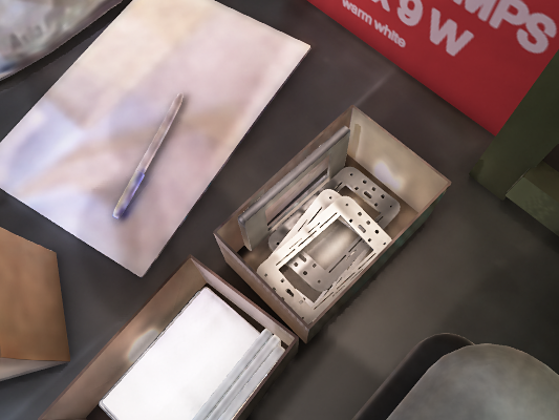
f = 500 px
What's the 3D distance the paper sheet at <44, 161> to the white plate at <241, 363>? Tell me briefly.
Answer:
They're about 11.7 in apart.
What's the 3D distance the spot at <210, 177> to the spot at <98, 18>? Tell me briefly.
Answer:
They're about 9.2 in apart.
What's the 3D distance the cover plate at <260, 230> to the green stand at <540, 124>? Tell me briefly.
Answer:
They're about 9.1 in apart.
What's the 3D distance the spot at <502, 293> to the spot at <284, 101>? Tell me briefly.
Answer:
They're about 10.8 in apart.
